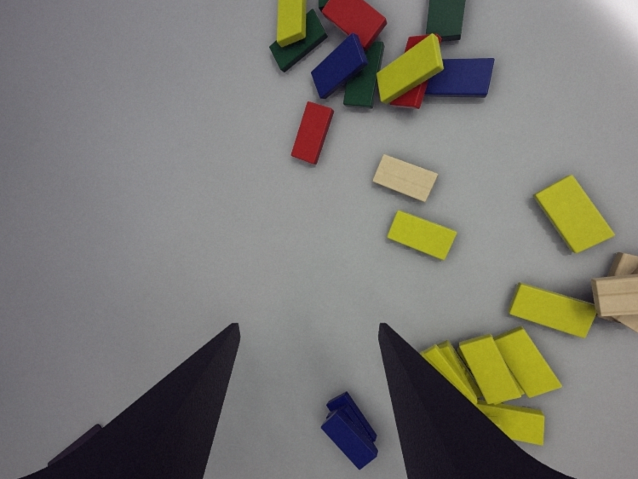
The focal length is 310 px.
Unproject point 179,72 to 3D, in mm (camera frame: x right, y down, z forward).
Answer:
(-127, -151, 283)

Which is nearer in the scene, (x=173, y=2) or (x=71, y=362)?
(x=173, y=2)

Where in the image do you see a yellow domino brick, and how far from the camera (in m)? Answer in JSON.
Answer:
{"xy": [478, 358], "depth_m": 0.202}

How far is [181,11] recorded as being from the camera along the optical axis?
275 mm

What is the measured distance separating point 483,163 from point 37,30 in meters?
0.482

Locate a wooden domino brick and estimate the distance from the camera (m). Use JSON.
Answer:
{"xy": [387, 171], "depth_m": 0.217}

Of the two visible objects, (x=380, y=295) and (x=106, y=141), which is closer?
(x=380, y=295)

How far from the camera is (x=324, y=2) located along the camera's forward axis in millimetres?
221

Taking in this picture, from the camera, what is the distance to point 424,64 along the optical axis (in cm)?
18.5

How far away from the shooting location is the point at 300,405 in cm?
27.5

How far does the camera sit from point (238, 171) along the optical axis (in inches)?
10.71

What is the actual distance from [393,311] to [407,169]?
4.16 inches

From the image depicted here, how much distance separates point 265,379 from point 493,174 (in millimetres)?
252

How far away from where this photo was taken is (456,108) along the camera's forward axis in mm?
204

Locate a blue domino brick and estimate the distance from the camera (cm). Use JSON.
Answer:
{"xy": [463, 79], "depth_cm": 19.4}

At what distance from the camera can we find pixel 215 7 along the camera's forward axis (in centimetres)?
26.2

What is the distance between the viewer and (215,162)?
28.0 cm

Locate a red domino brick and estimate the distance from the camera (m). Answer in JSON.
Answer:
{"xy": [365, 24], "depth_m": 0.205}

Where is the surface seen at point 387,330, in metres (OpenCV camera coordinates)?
(0.029, 0.038, 0.128)

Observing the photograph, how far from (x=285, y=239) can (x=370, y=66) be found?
0.472 ft

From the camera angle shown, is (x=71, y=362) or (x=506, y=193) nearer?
(x=506, y=193)
